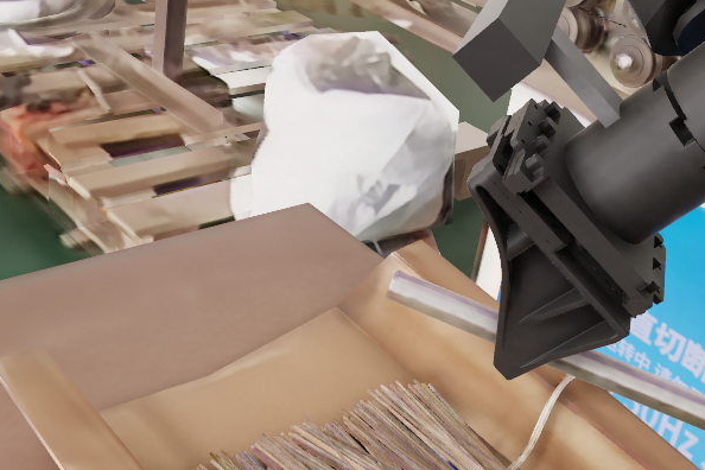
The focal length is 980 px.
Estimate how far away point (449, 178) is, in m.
1.77
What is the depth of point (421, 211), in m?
1.77
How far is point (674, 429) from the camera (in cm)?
120.1
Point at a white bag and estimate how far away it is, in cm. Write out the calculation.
Position in the image: (322, 128)
Edge pixels: (260, 129), (455, 141)
Apparent span = √((455 - 260)² + (141 - 129)²) = 195 px
Actual span ≈ 34.0 cm
Depth = focal length × actual span / apparent span = 980 × 34.0 / 195 = 170.9 cm
